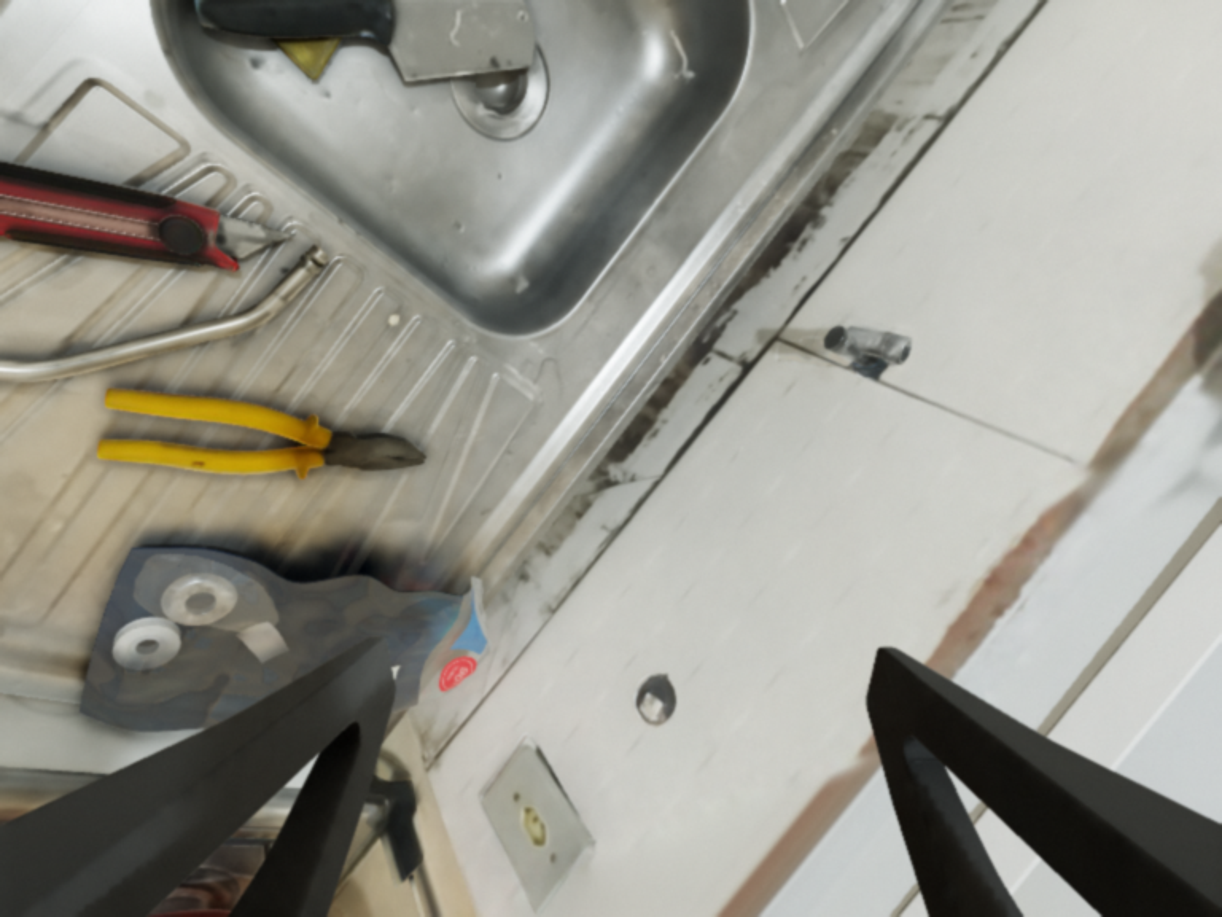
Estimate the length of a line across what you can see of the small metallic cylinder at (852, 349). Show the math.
Real span ≈ 6.5 cm
Endpoints: (824, 345), (905, 359)
Apparent span = √((905 - 824)² + (359 - 345)²) = 82 px
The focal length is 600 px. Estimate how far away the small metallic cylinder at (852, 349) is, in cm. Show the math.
Distance from the camera = focal length × real span / apparent span = 600 × 6.5 / 82 = 47.6 cm
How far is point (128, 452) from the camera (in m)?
0.400
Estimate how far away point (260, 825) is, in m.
0.517
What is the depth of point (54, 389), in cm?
38.0
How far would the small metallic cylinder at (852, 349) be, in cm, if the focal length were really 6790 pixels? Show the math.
Distance from the camera = focal length × real span / apparent span = 6790 × 6.5 / 82 = 538.2 cm
